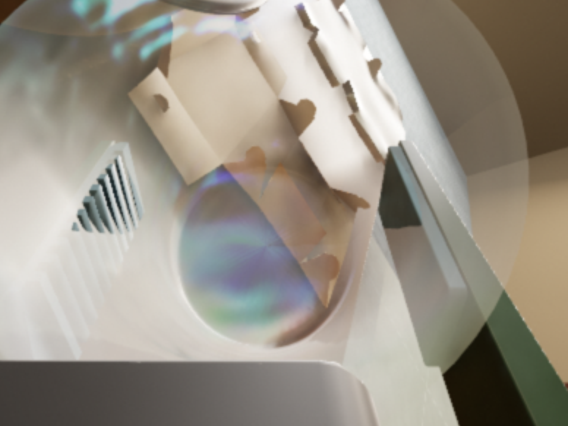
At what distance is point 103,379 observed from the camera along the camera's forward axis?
0.021m

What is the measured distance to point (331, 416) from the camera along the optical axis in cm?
1.9

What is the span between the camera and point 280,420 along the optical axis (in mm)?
19

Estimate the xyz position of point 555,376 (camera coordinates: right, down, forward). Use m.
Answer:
(0.036, 0.020, 0.058)

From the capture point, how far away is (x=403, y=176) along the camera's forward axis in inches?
3.63

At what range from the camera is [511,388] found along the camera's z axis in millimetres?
59

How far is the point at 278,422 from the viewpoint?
0.019 meters

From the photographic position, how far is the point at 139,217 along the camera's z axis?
0.377 feet

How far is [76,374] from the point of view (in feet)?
0.071

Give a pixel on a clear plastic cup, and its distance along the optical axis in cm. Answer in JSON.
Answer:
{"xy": [242, 142], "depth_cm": 14.4}
